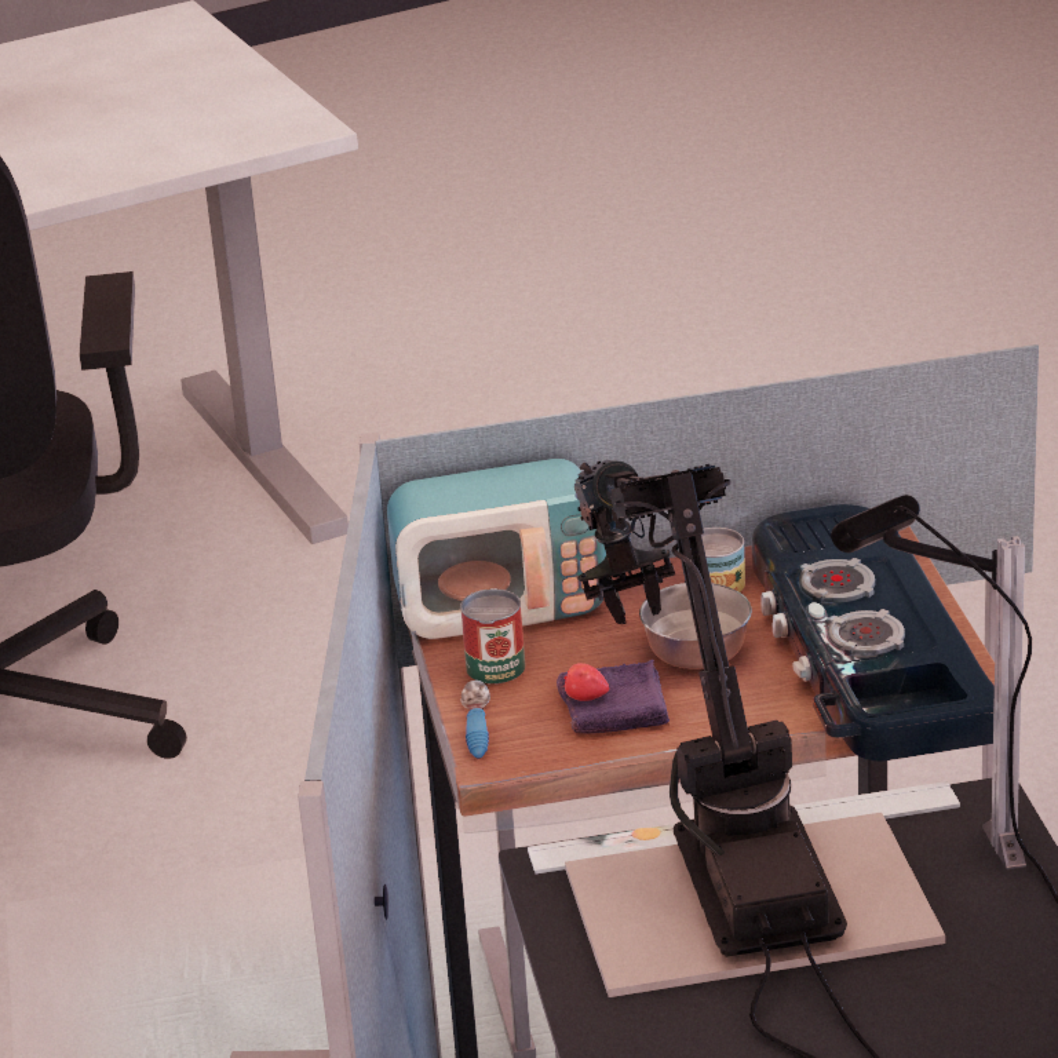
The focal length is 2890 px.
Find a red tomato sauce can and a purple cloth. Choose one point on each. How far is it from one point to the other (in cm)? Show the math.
Red tomato sauce can: pixel (503, 660), depth ≈ 312.2 cm
Purple cloth: pixel (621, 712), depth ≈ 303.2 cm
Offset in the image plane ≈ 13.0 cm
Depth offset = 312.2 - 303.2 = 9.0 cm
Distance = sqrt(offset in the image plane^2 + depth offset^2) = sqrt(13.0^2 + 9.0^2) = 15.8 cm
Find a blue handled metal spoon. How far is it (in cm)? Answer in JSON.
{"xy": [474, 730], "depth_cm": 303.1}
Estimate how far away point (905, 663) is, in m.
3.02
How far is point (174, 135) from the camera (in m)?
4.58
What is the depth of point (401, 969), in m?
3.28
